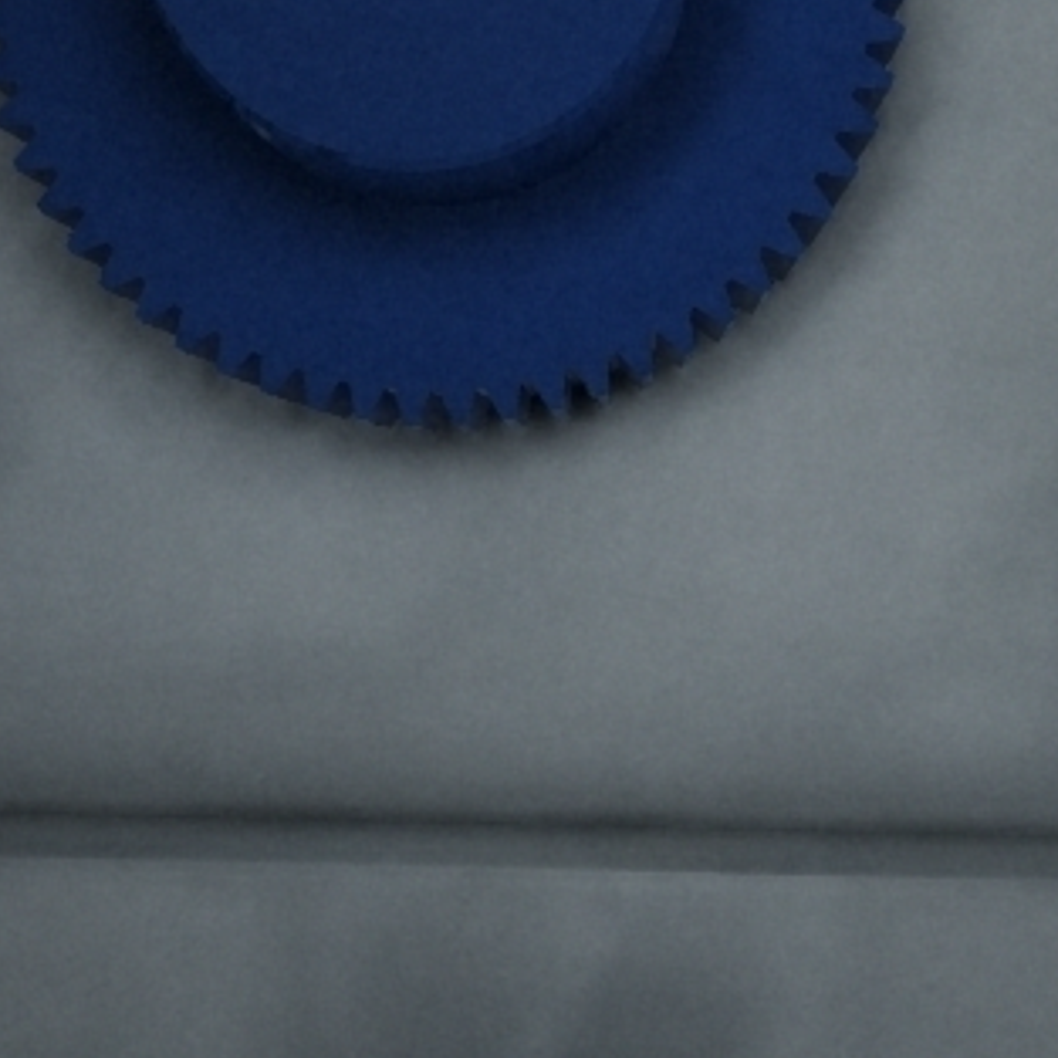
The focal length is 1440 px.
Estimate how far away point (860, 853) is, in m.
0.099
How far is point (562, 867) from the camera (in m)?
0.094
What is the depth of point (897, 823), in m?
0.107
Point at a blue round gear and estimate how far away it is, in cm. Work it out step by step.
Location: (414, 218)
Edges: (6, 96), (884, 96)
Size in pixels = 884 - 6 = 878 px
Real size ≈ 5.9 cm
Depth = focal length × real size / size in pixels = 1440 × 5.9 / 878 = 9.7 cm
